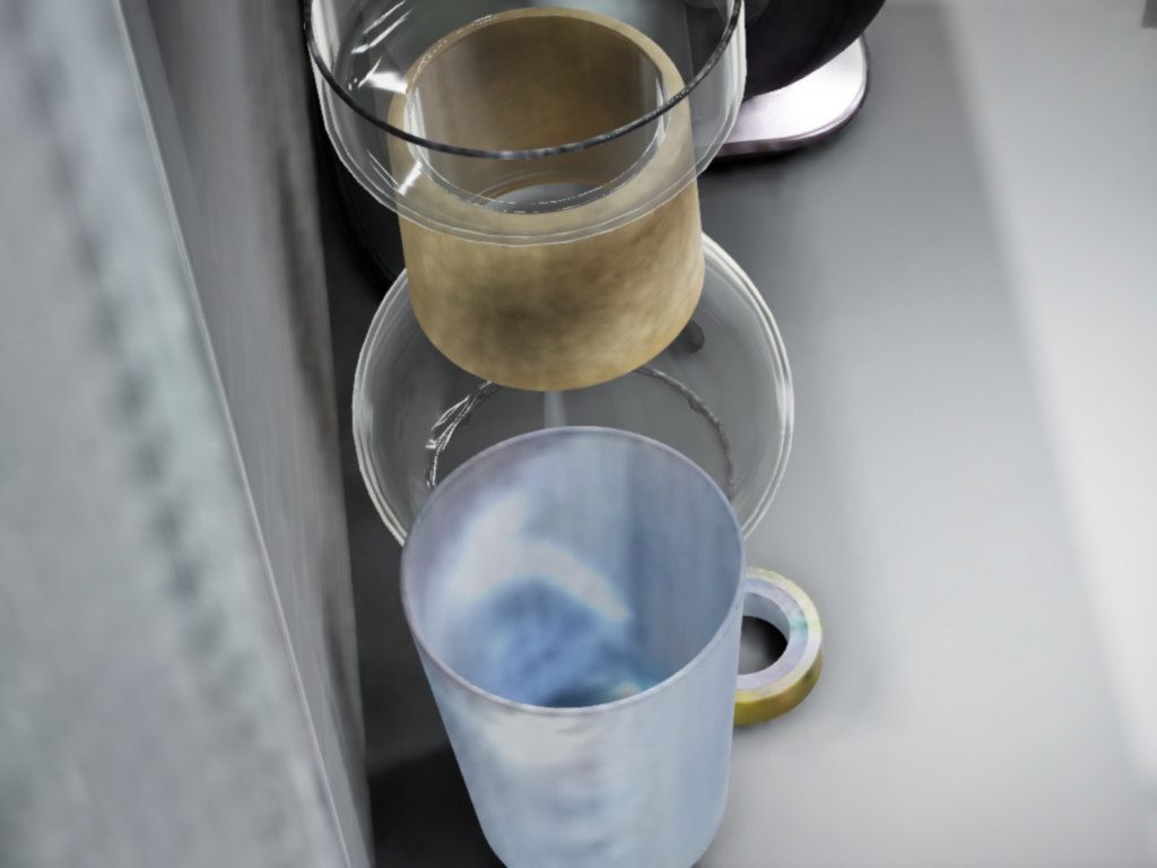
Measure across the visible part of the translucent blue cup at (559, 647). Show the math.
Physical size: about 8.3 cm
Opposite edges: (415, 647), (740, 647)
Size in the image = 740 - 415 = 325 px
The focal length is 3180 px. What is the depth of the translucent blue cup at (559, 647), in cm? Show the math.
Depth = focal length * physical size / size in the image = 3180 * 8.3 / 325 = 81.2 cm
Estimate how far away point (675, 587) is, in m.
0.878
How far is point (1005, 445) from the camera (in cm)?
97.6
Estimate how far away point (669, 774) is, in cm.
83.3
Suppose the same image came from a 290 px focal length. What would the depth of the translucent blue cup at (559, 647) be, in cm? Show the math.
Depth = focal length * physical size / size in the image = 290 * 8.3 / 325 = 7.4 cm
